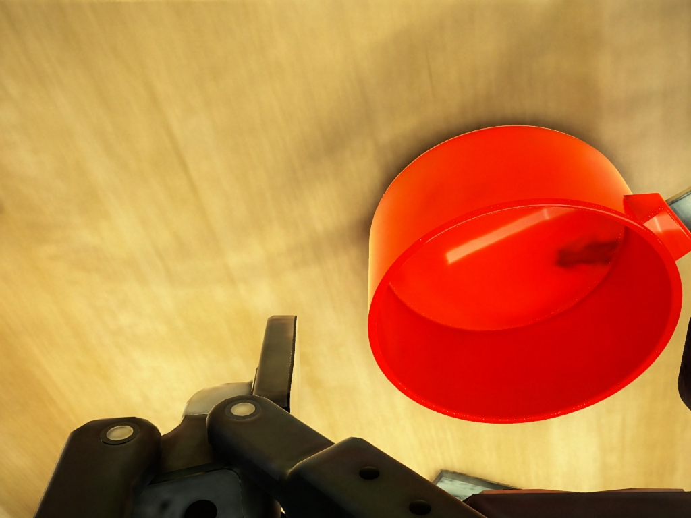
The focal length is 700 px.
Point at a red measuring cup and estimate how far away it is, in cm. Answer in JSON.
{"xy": [562, 282], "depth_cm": 20.1}
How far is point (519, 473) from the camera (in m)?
0.265
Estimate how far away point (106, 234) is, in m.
0.196
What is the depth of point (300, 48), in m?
0.161
